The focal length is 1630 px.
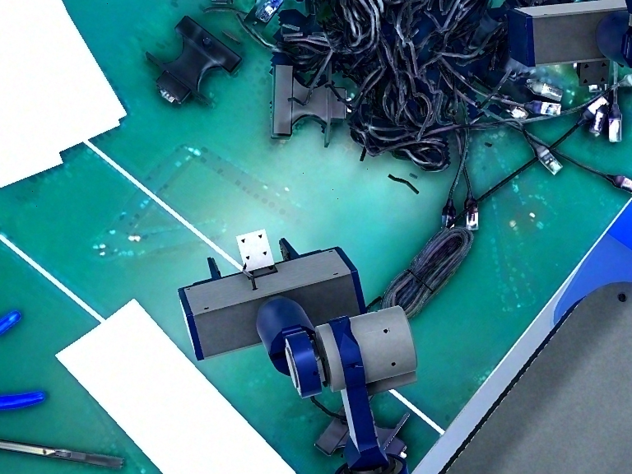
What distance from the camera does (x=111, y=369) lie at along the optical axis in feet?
5.27

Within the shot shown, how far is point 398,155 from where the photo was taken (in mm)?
1650

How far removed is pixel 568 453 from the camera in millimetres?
1989

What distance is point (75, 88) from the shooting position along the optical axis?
1.65 metres

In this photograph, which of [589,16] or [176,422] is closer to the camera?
[589,16]

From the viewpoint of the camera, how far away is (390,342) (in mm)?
1268

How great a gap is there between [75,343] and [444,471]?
2.080ft

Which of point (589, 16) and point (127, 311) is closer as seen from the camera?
point (589, 16)

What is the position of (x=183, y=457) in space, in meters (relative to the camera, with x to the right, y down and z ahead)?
(-0.129, 0.216, 1.595)

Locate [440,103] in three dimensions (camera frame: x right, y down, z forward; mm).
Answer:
(124, -133, 1622)

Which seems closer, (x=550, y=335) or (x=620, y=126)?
(x=620, y=126)

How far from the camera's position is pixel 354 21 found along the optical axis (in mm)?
1614

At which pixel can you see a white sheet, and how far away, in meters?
[209, 427], 1.601 meters

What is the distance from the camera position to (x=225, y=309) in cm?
140.3

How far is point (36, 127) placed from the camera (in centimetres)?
164.4

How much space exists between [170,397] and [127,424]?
0.163ft

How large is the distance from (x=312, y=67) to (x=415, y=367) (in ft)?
1.49

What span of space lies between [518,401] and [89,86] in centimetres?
68.6
